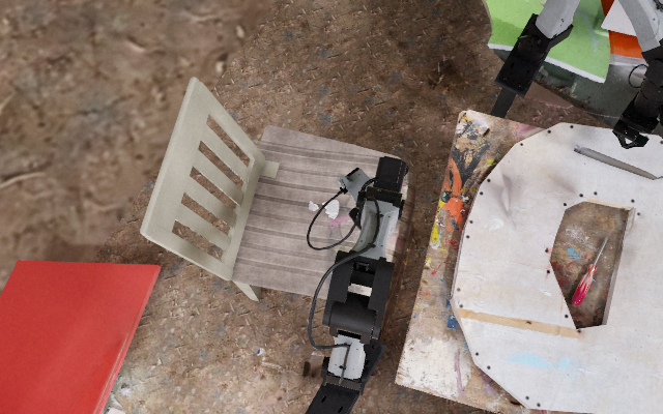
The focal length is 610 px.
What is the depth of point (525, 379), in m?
1.262
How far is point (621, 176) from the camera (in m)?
1.371
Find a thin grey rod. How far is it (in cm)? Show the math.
Pixel: (597, 157)
Opposite edges: (575, 147), (657, 179)
Size in the image = √((657 − 575)² + (179 − 147)²) = 88 px
Physical size ≈ 18.8 cm
Depth = focal length × physical size ÷ size in the image = 610 × 18.8 ÷ 88 = 130.3 cm
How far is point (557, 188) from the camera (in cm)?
137.0
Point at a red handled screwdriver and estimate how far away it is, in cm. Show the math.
Pixel: (581, 286)
Opposite edges: (574, 305), (607, 238)
Size in the image = √((607 − 574)² + (305 − 238)²) = 75 px
Physical size ≈ 17.2 cm
Depth = focal length × physical size ÷ size in the image = 610 × 17.2 ÷ 75 = 139.9 cm
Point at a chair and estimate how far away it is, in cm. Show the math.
Pixel: (289, 167)
Opposite edges: (231, 280), (291, 130)
Size in the image = √((291 − 231)² + (280 − 130)²) = 162 px
Physical size ≈ 42.2 cm
Depth = focal length × physical size ÷ size in the image = 610 × 42.2 ÷ 162 = 158.9 cm
